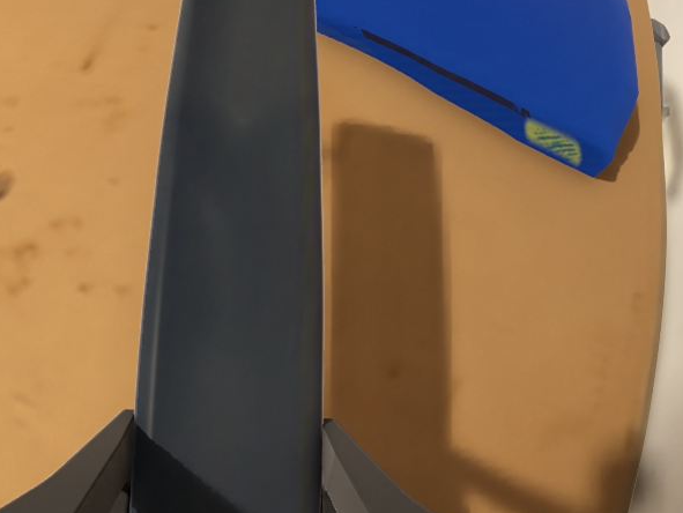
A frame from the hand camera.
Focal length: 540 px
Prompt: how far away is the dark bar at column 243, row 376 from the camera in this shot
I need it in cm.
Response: roughly 9.7 centimetres

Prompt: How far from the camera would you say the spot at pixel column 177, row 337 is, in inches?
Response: roughly 3.8 inches

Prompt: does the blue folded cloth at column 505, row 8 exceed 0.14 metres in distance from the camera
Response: yes

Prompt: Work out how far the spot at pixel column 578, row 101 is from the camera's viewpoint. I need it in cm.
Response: roughly 22.5 centimetres

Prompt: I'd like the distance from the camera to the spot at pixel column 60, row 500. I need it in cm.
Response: roughly 5.8 centimetres

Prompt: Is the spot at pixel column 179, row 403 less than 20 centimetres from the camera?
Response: yes

